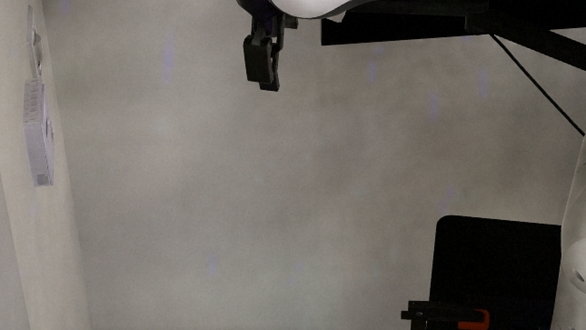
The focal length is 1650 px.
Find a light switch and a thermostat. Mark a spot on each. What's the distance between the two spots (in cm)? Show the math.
Light switch: at (35, 44), depth ≈ 219.3 cm
Thermostat: at (44, 142), depth ≈ 206.4 cm
Offset in the image plane ≈ 12.7 cm
Depth offset = 219.3 - 206.4 = 12.9 cm
Distance = √(offset in the image plane² + depth offset²) = √(12.7² + 12.9²) = 18.1 cm
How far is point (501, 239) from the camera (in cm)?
217.2
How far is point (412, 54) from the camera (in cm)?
250.8
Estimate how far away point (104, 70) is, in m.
2.492
